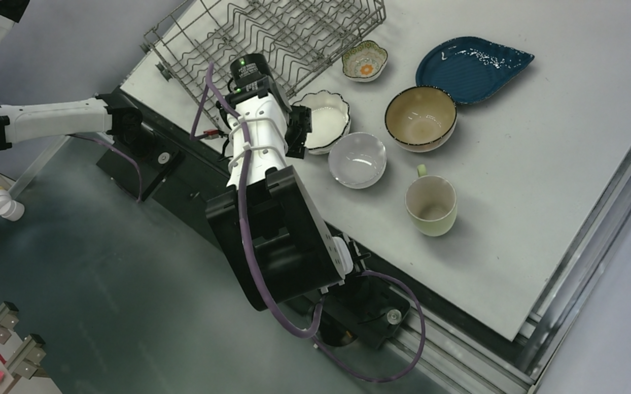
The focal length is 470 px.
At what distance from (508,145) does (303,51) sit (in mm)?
517

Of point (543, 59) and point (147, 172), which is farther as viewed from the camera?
point (147, 172)

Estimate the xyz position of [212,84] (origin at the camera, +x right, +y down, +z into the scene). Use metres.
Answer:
(-0.130, -0.143, 0.594)

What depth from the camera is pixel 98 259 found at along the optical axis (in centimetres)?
102.6

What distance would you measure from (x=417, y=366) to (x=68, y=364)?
2.261 feet

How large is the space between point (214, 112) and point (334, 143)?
1.124 feet

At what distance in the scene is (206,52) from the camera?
1.177m

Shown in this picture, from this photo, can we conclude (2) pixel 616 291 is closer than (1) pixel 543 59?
Yes

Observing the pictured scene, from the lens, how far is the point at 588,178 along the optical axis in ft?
2.589

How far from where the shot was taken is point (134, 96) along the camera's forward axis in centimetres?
121.3

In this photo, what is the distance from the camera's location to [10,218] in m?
1.138

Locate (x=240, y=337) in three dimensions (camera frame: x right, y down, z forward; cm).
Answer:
(-13.7, 25.6, 85.6)

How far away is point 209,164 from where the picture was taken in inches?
41.82

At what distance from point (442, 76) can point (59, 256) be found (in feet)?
3.043

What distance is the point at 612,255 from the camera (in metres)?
0.772

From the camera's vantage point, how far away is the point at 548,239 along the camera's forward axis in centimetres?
76.9

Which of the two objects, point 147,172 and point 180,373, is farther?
point 147,172
